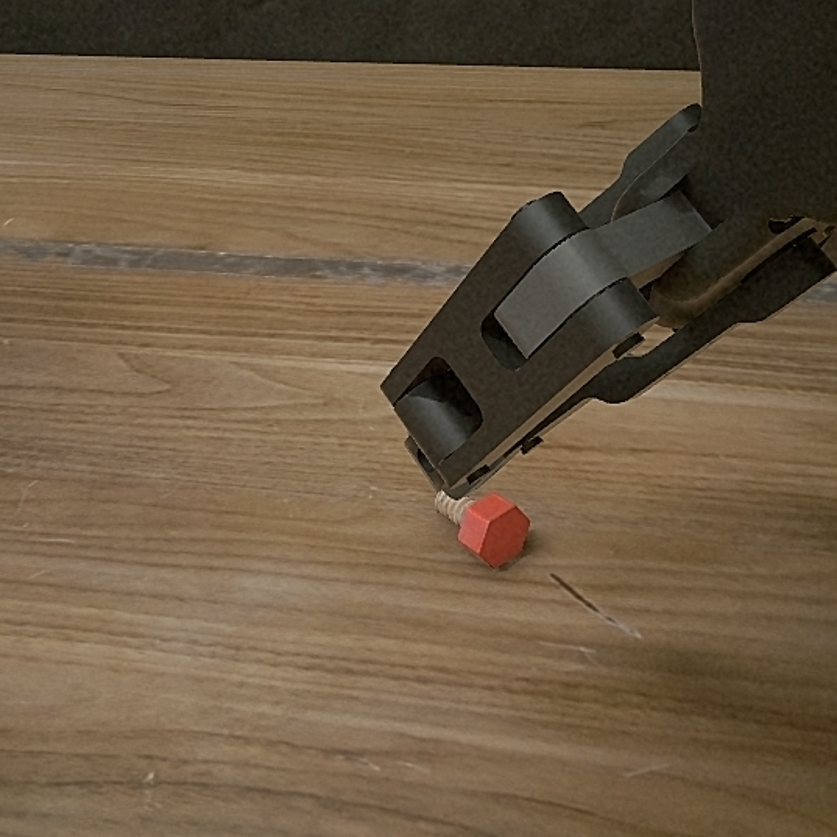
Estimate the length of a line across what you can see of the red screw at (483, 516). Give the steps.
Real span ≈ 2.2 cm
Endpoints: (461, 542), (501, 497)
Span in the image = sqrt((501 - 461)^2 + (542 - 497)^2) = 60 px
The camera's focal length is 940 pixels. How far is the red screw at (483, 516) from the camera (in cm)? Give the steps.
Depth = focal length * real span / span in the image = 940 * 2.2 / 60 = 34.5 cm
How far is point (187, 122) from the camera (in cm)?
62.8
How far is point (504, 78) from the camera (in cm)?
65.4
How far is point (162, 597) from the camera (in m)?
0.341
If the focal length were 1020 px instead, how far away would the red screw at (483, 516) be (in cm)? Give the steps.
Depth = focal length * real span / span in the image = 1020 * 2.2 / 60 = 37.4 cm
